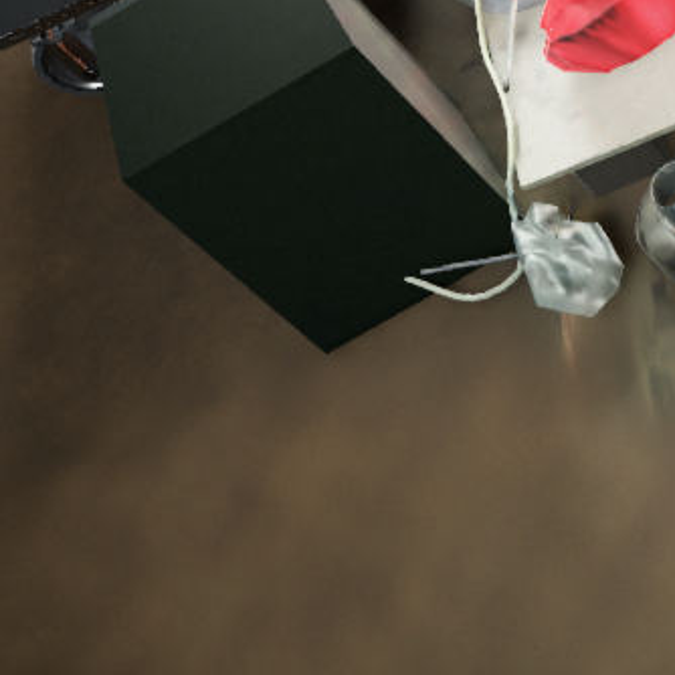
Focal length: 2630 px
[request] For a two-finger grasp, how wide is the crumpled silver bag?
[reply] 13 centimetres
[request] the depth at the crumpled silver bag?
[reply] 291 centimetres
